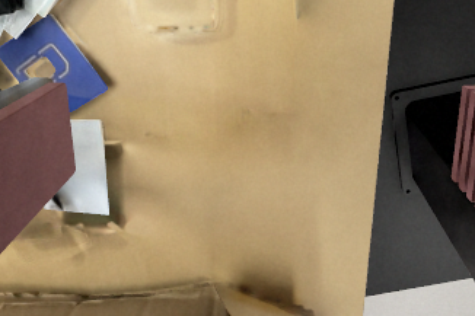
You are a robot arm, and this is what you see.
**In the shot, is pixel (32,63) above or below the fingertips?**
In the shot, pixel (32,63) is above the fingertips.

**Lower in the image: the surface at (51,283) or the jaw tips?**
In the image, the surface at (51,283) appears lower than the jaw tips.

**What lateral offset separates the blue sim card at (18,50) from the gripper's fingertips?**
Close to 14 centimetres left.

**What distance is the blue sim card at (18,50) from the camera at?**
Roughly 27 centimetres.

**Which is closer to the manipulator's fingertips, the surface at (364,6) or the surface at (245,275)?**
It's the surface at (364,6).

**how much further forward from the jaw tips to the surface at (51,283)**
Around 17 centimetres to go.

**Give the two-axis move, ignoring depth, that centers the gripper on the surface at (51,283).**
Adjust 14 centimetres left and 17 centimetres down.

